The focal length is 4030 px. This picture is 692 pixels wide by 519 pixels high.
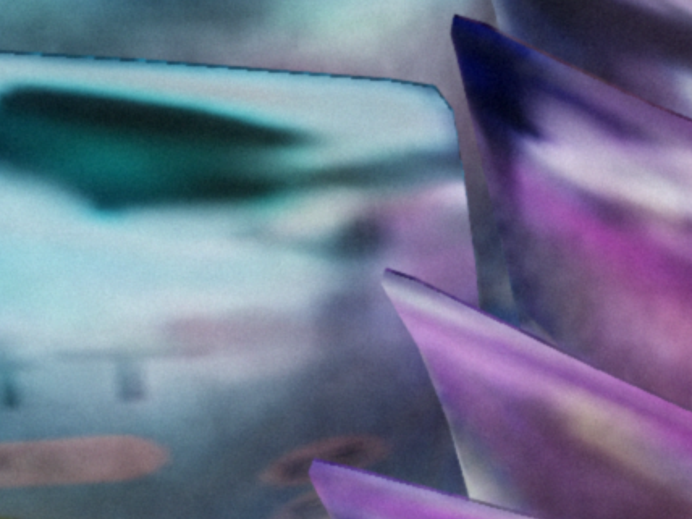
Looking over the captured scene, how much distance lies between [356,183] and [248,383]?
0.176 ft

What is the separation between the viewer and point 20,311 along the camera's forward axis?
51.6 centimetres

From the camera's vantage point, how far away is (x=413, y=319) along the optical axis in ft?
1.576

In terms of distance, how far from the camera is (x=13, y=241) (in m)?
0.505

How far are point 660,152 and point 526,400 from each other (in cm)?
3.4

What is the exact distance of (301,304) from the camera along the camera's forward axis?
1.691ft

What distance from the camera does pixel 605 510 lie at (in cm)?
49.8

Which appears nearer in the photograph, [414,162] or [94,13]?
[414,162]

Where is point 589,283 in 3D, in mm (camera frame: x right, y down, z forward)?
(31, 3, 519)

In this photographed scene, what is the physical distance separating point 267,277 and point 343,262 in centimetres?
1.0

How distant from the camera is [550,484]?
1.649 feet

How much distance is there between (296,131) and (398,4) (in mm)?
48

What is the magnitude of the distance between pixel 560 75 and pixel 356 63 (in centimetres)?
6.5

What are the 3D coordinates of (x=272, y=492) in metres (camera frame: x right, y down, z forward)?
(-0.010, 0.033, 0.567)

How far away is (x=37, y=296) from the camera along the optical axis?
1.685ft

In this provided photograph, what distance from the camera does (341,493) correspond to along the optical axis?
469 millimetres

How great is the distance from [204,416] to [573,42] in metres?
0.075

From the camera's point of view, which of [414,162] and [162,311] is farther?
[162,311]

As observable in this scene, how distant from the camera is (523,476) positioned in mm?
507

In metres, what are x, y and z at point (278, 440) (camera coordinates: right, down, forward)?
(-0.009, 0.025, 0.551)
